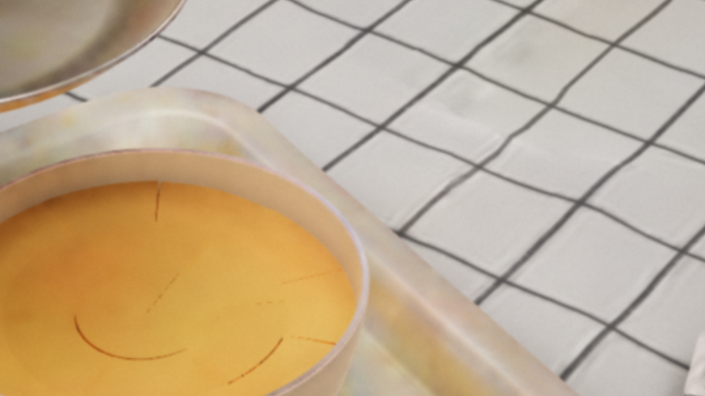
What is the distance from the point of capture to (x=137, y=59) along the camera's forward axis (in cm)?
73.2

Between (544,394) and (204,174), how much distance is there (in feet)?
0.372

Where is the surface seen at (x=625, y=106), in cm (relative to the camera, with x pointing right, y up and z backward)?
(9.4, 3.1, -71.7)

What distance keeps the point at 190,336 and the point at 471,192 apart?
0.513 ft

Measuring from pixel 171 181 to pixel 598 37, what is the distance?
22.0 cm

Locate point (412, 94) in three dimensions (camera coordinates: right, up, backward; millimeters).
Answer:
(21, 36, -718)

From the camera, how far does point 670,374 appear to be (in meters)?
0.604

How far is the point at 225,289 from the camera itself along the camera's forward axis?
0.559 metres

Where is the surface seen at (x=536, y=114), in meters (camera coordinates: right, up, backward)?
(0.063, 0.029, -0.712)

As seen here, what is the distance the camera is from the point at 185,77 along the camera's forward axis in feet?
2.371

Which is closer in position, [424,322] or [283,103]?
[424,322]

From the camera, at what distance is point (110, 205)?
1.912 feet

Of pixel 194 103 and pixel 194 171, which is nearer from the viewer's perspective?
pixel 194 171

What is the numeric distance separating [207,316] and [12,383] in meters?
0.055

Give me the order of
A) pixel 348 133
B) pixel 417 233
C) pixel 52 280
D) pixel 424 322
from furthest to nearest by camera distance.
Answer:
1. pixel 348 133
2. pixel 417 233
3. pixel 424 322
4. pixel 52 280

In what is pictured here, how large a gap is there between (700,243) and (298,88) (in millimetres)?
152

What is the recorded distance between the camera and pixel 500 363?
1.903 ft

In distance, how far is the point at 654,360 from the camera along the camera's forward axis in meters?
0.608

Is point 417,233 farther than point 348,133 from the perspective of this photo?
No

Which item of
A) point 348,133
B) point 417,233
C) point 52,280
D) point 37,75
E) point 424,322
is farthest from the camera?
point 348,133

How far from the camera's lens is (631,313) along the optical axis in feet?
2.050

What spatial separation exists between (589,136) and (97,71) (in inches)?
10.08

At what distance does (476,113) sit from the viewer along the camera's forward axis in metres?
0.712
